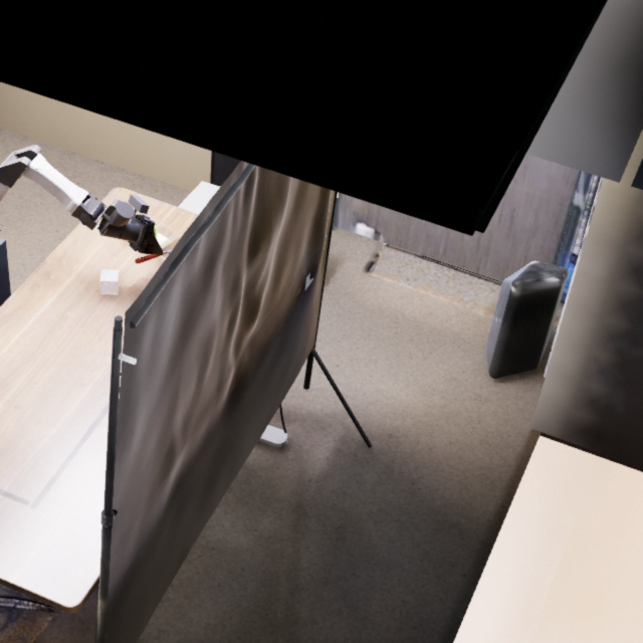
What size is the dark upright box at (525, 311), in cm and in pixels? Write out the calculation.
True size ≈ 46.0 cm
Edges: (506, 376), (540, 262)
Size in pixels = √((540 - 506)² + (376 - 262)²) = 119 px
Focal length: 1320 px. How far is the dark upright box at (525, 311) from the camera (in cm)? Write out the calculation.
Distance from the camera = focal length × true size / size in pixels = 1320 × 46.0 / 119 = 510.3 cm
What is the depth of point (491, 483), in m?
4.668
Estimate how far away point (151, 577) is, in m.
3.549
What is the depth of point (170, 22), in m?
2.042
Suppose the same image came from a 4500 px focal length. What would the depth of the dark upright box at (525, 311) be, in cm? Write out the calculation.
Distance from the camera = focal length × true size / size in pixels = 4500 × 46.0 / 119 = 1739.5 cm
